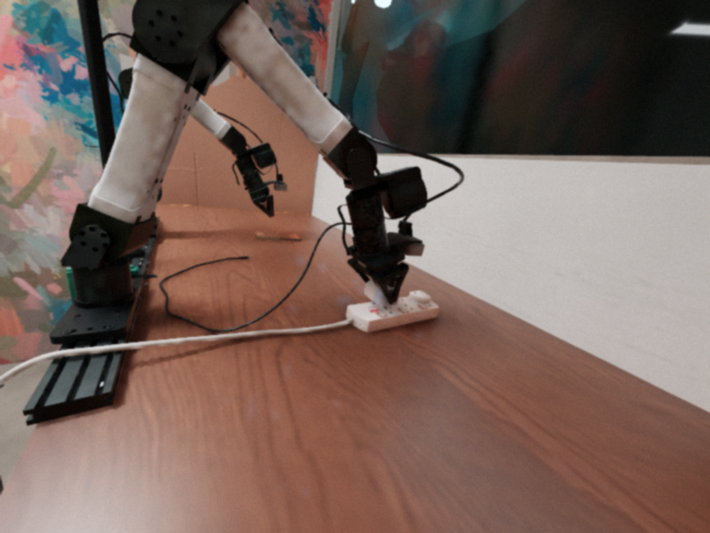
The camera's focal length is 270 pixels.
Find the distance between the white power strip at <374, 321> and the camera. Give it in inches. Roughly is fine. 19 in
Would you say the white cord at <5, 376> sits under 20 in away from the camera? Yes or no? yes
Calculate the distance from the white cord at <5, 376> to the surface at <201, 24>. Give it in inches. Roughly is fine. 17 in
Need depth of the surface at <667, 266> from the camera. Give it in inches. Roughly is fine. 17 in
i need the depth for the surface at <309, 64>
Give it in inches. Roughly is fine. 54 in
